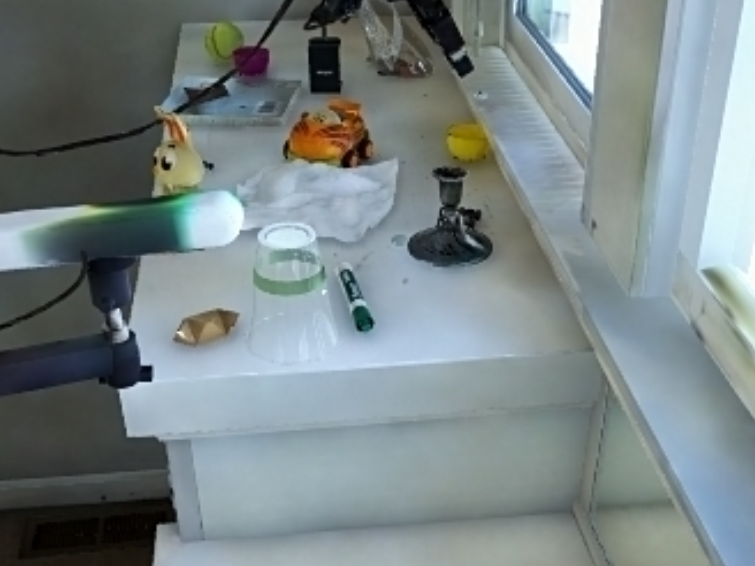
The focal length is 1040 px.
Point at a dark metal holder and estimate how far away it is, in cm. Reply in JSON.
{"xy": [429, 249], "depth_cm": 112.8}
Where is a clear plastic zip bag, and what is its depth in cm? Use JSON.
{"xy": [383, 21], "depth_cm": 168.0}
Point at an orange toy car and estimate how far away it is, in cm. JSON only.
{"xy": [351, 141], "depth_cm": 131.8}
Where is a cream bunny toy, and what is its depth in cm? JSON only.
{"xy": [178, 150], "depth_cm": 114.4}
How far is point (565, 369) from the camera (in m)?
0.990
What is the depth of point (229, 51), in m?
1.663
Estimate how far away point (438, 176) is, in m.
1.101
